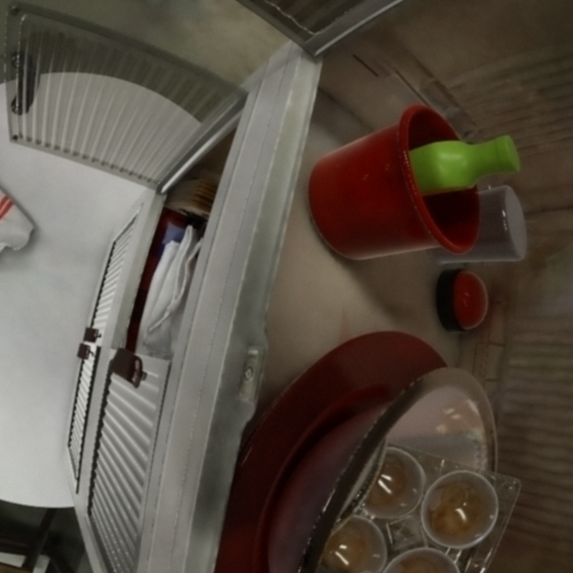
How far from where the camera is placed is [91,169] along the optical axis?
0.641 meters

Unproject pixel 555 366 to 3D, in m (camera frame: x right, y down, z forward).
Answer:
(0.250, 0.062, 0.270)

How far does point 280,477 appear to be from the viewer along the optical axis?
187mm

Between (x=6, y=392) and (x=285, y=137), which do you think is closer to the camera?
(x=285, y=137)

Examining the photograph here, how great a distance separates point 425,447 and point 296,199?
0.638 ft

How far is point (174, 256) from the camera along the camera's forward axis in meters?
0.390

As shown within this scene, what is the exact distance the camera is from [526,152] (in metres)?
0.262

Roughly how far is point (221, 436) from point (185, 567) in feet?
0.207

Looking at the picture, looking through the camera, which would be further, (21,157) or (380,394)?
(21,157)

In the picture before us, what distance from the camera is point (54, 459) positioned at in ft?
1.738

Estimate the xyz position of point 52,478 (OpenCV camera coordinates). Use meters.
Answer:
(-0.444, 0.344, 0.518)

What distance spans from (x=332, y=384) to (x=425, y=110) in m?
0.168

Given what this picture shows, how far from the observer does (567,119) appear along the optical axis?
0.209 m

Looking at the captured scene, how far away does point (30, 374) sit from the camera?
1.743 ft

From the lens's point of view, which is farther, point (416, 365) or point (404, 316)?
point (404, 316)

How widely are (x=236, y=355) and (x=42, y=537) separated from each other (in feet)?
3.694

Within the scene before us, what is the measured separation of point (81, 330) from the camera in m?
0.602
